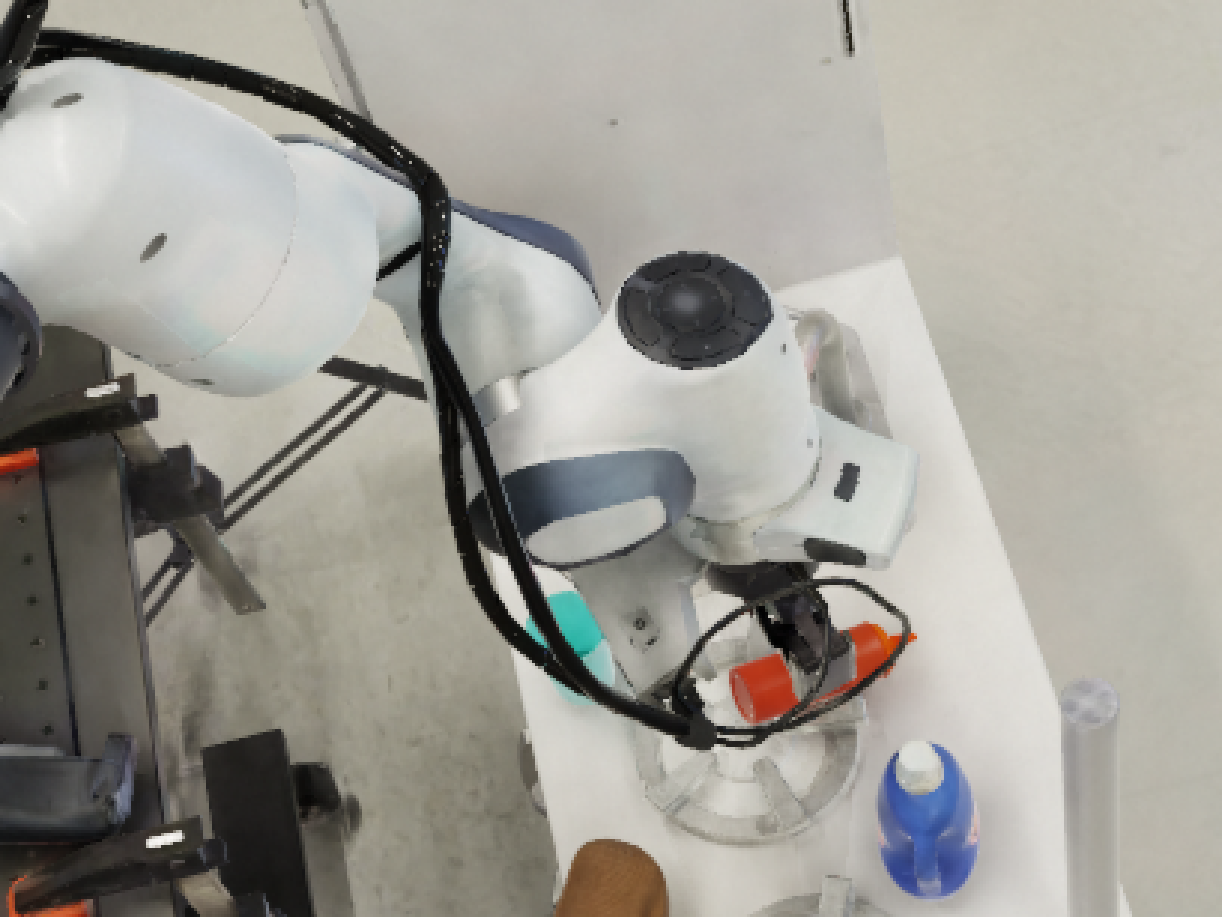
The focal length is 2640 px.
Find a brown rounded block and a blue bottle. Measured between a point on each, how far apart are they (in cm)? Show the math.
Brown rounded block: pixel (622, 909), depth ≈ 145.6 cm
Blue bottle: pixel (909, 834), depth ≈ 141.5 cm
Gap in the image plane ≈ 15.6 cm
Depth gap = 145.6 − 141.5 = 4.1 cm
Distance = √(gap in the image plane² + depth gap²) = √(15.6² + 4.1²) = 16.1 cm
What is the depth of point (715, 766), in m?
1.538
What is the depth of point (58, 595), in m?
1.364
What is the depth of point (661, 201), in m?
1.628
